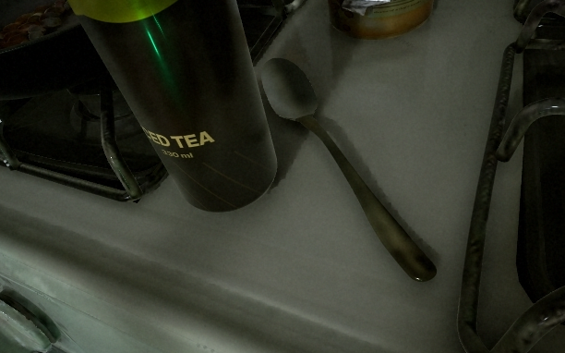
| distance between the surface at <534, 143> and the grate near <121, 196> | 22.8 cm |
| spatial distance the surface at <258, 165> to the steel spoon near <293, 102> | 8.1 cm |
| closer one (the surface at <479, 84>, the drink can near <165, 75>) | the drink can near <165, 75> |
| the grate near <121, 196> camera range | 21.6 cm |
